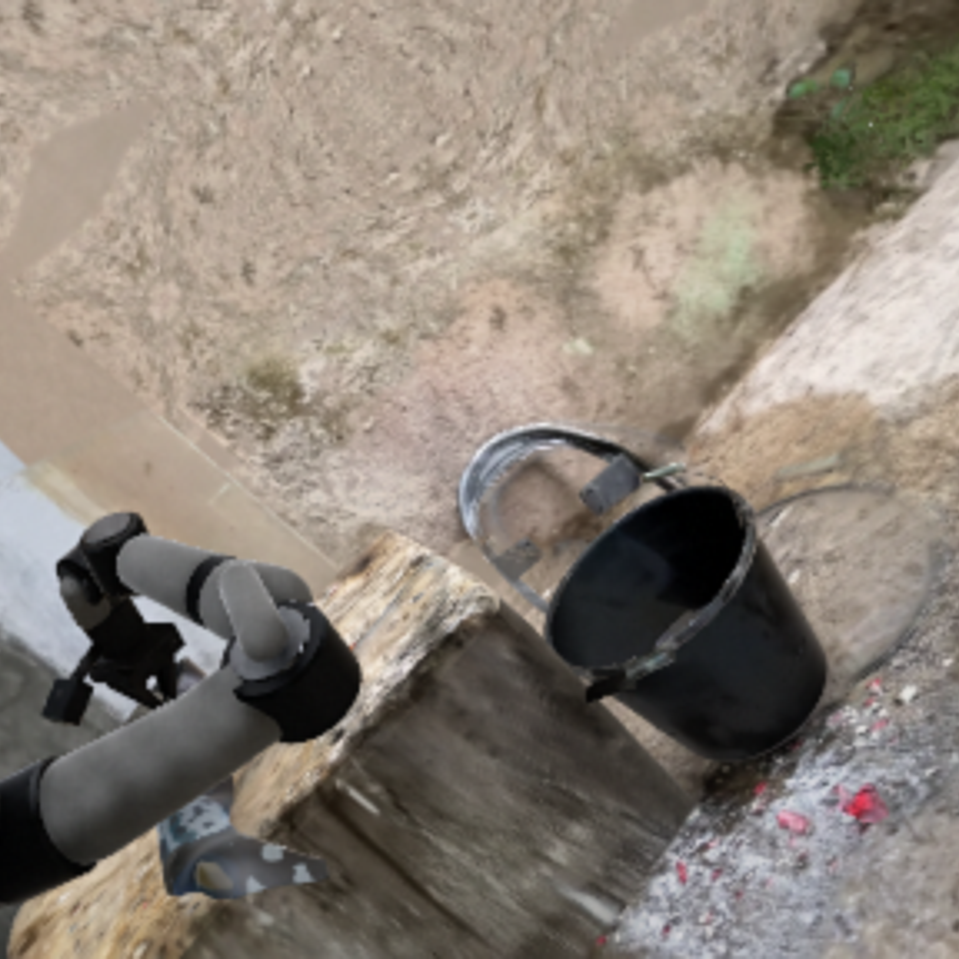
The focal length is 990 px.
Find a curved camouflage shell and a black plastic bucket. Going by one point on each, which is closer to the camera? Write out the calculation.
Curved camouflage shell: pixel (204, 827), depth ≈ 101.4 cm
Black plastic bucket: pixel (684, 617), depth ≈ 131.3 cm
Comparison: 101.4 < 131.3
Closer: curved camouflage shell
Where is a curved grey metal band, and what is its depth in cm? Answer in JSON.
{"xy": [501, 447], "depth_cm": 166.9}
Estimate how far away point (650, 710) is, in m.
1.133
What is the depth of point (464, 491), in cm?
164.2
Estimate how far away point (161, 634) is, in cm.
101.4
